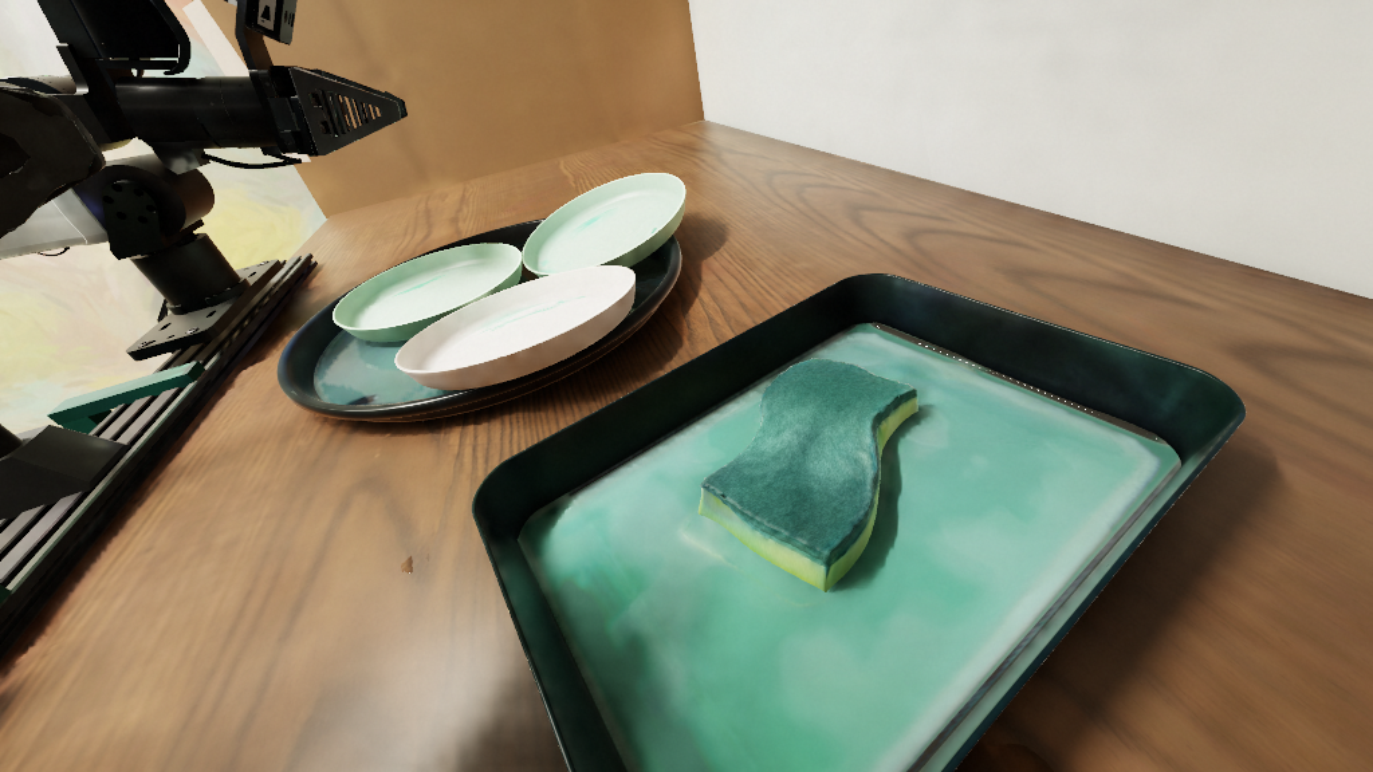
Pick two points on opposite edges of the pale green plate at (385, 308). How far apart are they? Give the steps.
Real size: about 18.7 cm
Edge pixels: (346, 330), (513, 246)
Size in pixels = sqrt((513 - 346)^2 + (330 - 246)^2) = 187 px
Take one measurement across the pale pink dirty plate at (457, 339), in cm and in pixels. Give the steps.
Real size: about 15.9 cm
Edge pixels: (404, 372), (635, 288)
Size in pixels = sqrt((635 - 404)^2 + (372 - 288)^2) = 246 px
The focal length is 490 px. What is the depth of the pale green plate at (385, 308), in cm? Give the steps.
Distance from the camera = focal length * real size / size in pixels = 490 * 18.7 / 187 = 49.0 cm
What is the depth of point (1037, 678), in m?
0.16
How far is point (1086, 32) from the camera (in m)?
0.36
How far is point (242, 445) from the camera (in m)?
0.36
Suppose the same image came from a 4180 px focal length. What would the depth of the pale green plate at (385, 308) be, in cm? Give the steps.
Distance from the camera = focal length * real size / size in pixels = 4180 * 18.7 / 187 = 418.0 cm
